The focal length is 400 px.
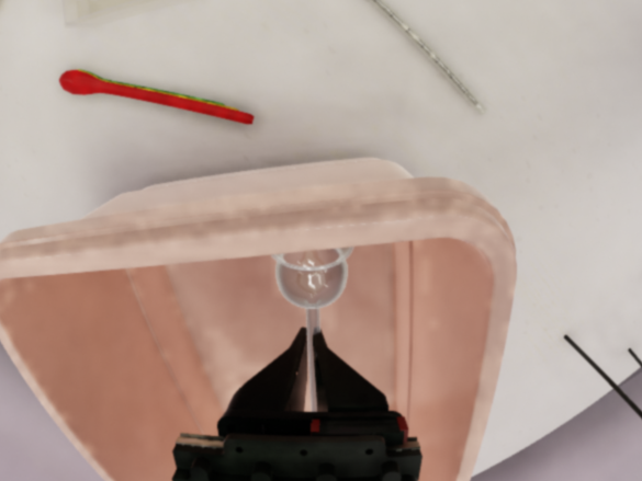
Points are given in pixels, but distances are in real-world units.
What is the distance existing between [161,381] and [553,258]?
311mm

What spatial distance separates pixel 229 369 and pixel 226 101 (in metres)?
0.223

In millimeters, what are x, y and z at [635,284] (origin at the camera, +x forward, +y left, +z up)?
(287, -293, -42)

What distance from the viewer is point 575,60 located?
206 mm

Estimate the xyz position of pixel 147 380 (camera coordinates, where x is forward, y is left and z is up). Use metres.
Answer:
(0.242, 0.118, -0.096)

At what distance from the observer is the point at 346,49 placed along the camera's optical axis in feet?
0.699

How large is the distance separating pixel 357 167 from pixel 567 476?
470 millimetres

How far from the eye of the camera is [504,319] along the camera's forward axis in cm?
12.0

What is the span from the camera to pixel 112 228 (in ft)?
0.382

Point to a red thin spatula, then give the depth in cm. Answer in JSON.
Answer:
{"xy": [80, 84], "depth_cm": 21.1}

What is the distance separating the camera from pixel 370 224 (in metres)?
0.105

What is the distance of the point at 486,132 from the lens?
23.3 centimetres

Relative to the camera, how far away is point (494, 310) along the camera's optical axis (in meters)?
0.118

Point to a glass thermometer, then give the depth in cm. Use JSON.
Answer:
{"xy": [426, 48], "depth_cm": 20.6}

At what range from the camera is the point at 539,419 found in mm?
372

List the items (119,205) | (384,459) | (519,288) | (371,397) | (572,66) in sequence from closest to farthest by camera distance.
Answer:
(384,459), (371,397), (119,205), (572,66), (519,288)

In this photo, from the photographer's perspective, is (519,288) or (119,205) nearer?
(119,205)

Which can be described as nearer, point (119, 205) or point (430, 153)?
point (119, 205)

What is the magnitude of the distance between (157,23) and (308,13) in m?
0.094
